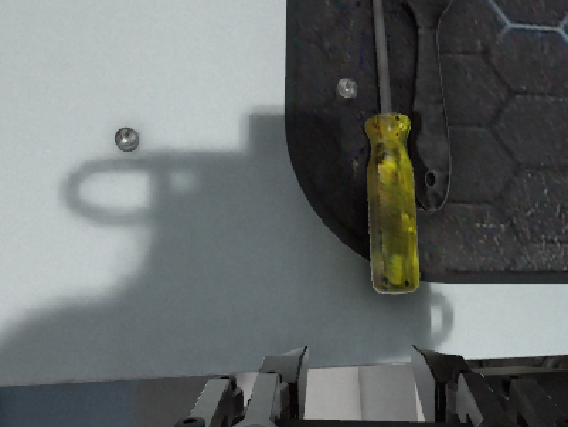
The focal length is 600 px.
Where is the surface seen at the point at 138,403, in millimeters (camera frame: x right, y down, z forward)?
(-107, 139, 444)

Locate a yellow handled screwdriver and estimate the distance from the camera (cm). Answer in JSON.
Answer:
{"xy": [384, 204], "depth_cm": 27.5}

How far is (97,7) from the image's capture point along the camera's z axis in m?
0.303

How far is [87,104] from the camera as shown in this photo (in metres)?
0.292

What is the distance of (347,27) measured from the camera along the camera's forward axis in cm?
31.8

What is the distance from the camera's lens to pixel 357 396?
46.5 cm

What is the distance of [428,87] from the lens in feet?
1.002

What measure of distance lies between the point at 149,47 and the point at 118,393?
10.33 inches

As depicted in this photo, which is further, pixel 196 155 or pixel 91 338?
pixel 196 155

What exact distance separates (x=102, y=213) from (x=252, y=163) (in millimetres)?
74

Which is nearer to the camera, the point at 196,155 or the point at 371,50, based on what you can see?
the point at 196,155

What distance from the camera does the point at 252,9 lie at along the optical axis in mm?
315

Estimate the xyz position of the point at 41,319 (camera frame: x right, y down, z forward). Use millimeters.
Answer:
(-106, 47, 268)

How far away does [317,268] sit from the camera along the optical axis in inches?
11.42

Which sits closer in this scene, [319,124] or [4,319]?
[4,319]

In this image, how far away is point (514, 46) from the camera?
0.330 meters

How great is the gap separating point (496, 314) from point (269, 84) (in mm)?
163

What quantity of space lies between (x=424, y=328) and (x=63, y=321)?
0.550 feet
